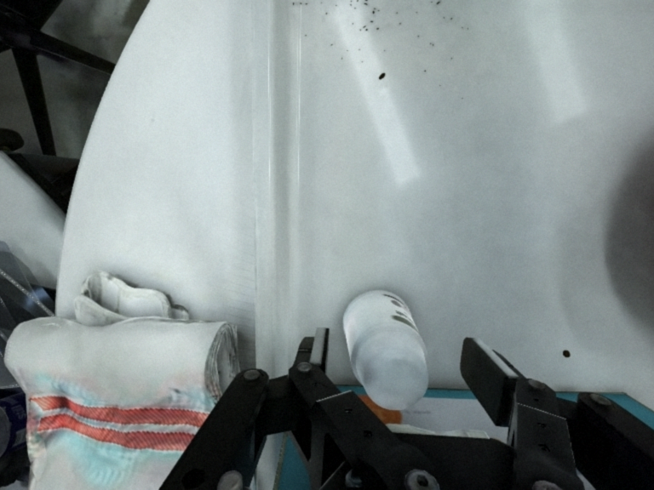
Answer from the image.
The distance from the camera to the white small bottle @ (387,339) is 14.2 cm.
Depth comparison of the spot at pixel (609,45) and the office chair @ (22,19): the farther is the office chair @ (22,19).
Measured from the camera, the spot at pixel (141,192) is 20.2 cm away.
Of the spot at pixel (488,94) and the spot at pixel (389,369), the camera is closer to the spot at pixel (389,369).
The distance from the camera to the spot at pixel (581,253) is 19.2 cm.
The estimated depth of the spot at pixel (370,87) from the camera is 18.4 cm.
